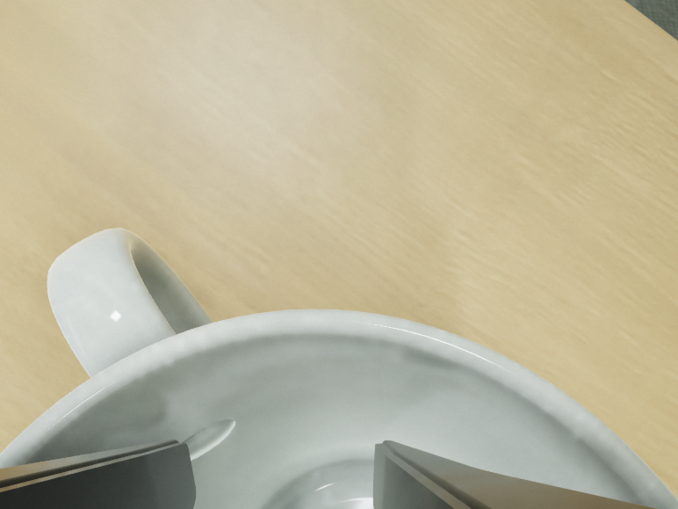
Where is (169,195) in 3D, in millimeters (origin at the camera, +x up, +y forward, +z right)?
(18, 174, -51)

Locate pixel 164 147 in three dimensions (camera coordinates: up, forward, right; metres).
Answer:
(0.032, 0.175, -0.053)

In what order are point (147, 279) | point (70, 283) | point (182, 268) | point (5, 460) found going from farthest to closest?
point (182, 268) → point (147, 279) → point (70, 283) → point (5, 460)

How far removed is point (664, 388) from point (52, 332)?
0.618 feet

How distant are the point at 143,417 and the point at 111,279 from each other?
0.02 meters

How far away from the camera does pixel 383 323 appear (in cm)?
6.6

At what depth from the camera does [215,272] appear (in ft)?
0.57

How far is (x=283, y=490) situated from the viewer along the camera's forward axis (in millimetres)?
162

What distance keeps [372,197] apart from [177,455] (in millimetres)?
113

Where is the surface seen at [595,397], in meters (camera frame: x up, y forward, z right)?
(-0.044, 0.175, 0.079)

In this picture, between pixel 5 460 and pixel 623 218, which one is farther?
pixel 623 218

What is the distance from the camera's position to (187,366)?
0.230ft

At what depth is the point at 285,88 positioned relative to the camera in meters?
0.18

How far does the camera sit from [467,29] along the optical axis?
179mm

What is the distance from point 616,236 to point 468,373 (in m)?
0.14

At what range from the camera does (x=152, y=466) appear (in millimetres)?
67

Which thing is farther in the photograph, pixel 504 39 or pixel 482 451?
pixel 504 39

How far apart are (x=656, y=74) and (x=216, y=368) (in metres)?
0.17

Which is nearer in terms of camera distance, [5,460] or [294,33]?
[5,460]

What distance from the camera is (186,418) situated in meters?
0.09

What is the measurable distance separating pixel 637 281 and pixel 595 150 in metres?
0.04

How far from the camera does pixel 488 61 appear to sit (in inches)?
7.04

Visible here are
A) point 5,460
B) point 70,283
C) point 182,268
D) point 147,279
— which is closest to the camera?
point 5,460
